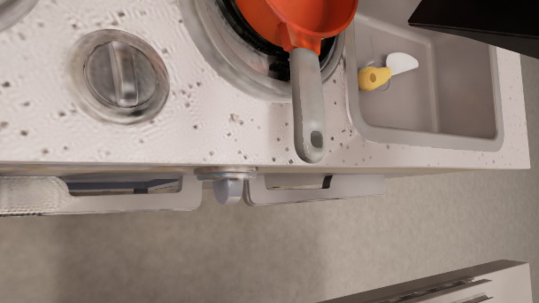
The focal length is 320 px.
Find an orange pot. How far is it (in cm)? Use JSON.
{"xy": [301, 17], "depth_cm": 22.0}
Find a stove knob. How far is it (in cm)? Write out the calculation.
Pixel: (128, 77)
Edges: (96, 100), (144, 53)
Size in pixels = √((144 − 96)² + (100 − 53)²) = 67 px
Physical size ≈ 3.7 cm
Depth = focal length × physical size / size in pixels = 320 × 3.7 / 67 = 17.7 cm
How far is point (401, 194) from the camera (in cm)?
123.1
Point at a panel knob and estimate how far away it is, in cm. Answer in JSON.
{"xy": [224, 188], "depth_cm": 25.9}
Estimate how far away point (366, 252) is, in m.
1.118
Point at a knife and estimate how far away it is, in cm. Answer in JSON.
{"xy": [404, 64], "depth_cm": 40.9}
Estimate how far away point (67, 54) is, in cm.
16.6
